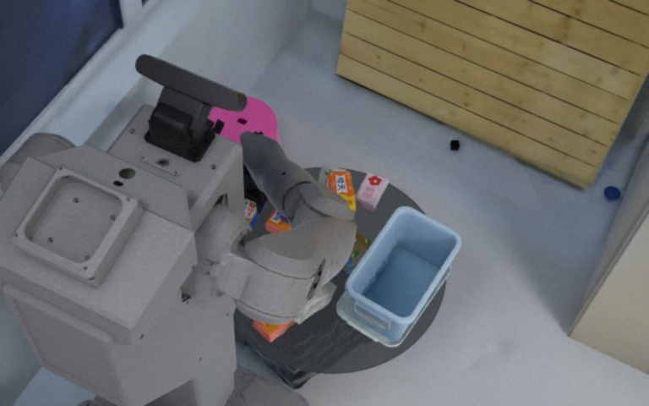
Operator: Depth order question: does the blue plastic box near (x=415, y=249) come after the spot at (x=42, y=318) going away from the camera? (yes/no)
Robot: yes
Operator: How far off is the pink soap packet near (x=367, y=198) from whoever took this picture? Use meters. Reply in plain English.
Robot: Maybe 2.43 m.
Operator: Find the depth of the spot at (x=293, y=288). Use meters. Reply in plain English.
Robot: Close to 1.40 m.
